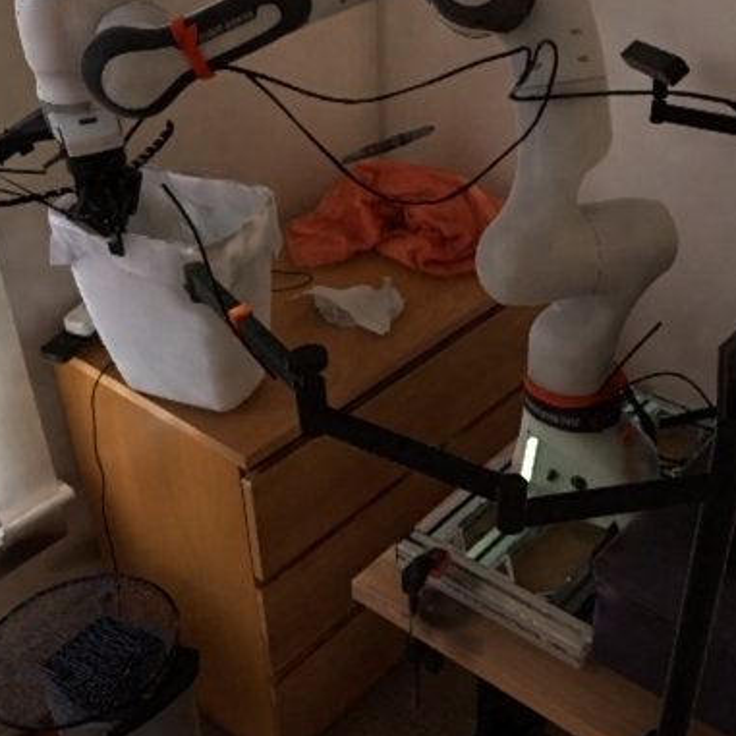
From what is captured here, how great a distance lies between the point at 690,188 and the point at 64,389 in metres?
1.114

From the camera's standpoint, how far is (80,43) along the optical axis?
4.103 ft

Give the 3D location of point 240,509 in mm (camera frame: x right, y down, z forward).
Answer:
(-185, 208, 1604)

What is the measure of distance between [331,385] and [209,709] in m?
0.775

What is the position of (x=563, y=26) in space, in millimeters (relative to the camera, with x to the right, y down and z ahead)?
(216, -377, 1172)

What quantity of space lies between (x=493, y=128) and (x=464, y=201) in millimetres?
200

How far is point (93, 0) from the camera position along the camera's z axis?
4.069 feet

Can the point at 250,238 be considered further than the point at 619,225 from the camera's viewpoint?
Yes

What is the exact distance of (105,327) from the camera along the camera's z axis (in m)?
1.573

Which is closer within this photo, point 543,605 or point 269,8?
point 269,8

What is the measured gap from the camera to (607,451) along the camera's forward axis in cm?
134.5

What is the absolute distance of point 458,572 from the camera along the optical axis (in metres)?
1.317

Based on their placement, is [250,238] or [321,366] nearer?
[321,366]

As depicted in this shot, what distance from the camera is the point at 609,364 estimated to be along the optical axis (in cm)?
132.2

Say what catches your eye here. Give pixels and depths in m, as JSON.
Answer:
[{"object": "white napkin", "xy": [369, 315], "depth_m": 1.786}]

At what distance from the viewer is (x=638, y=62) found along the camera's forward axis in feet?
5.214

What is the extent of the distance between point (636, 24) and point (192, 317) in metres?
0.895

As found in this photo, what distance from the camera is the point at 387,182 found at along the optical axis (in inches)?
77.26
